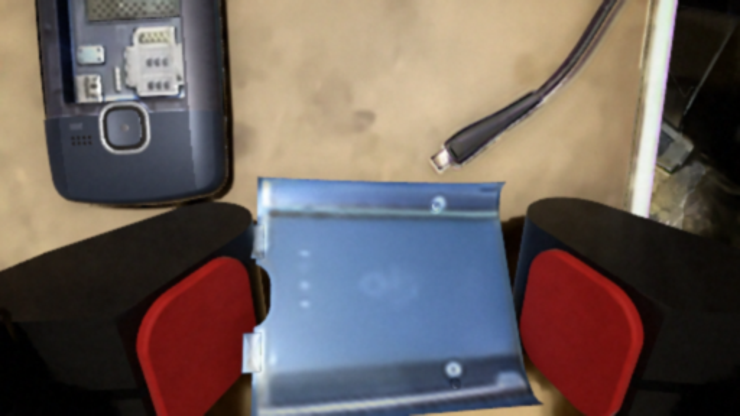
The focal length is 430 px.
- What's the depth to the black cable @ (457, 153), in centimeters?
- around 14.6cm
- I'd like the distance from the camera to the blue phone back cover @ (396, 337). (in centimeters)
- around 11.1cm
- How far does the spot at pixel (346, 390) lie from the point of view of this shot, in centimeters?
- around 10.3cm
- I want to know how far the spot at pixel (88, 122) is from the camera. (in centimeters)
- around 13.9cm
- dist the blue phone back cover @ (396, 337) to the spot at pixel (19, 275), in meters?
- around 0.084m
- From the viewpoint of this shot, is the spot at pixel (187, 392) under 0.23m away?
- yes
